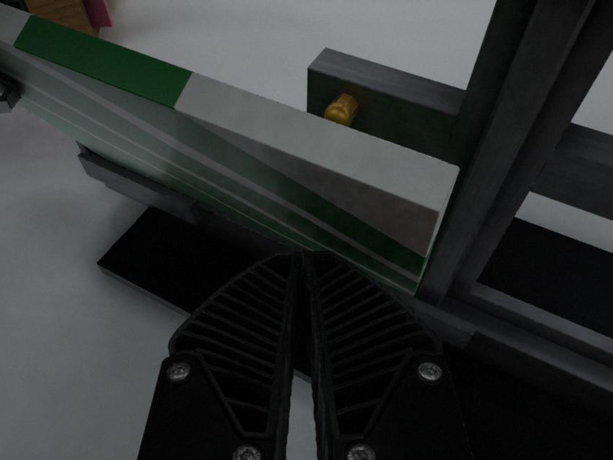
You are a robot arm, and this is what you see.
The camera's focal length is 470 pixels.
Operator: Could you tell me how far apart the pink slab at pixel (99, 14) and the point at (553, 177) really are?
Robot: Straight line: 12.1 in.
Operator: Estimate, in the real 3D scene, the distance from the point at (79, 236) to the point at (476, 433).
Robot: That's roughly 7.6 in.
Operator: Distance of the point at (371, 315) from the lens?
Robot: Around 4.6 in.
